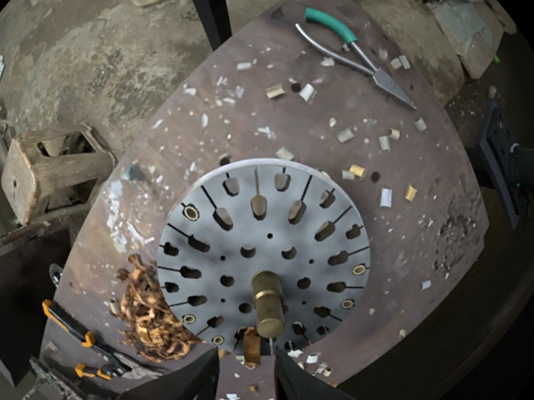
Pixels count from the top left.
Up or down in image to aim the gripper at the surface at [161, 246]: up
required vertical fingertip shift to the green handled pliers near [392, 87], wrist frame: up by 21 cm
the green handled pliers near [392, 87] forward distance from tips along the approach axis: 6 cm
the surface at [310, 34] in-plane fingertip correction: right by 6 cm and up by 26 cm
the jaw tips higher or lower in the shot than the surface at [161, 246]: lower
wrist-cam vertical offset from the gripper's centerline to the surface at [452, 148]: up by 16 cm
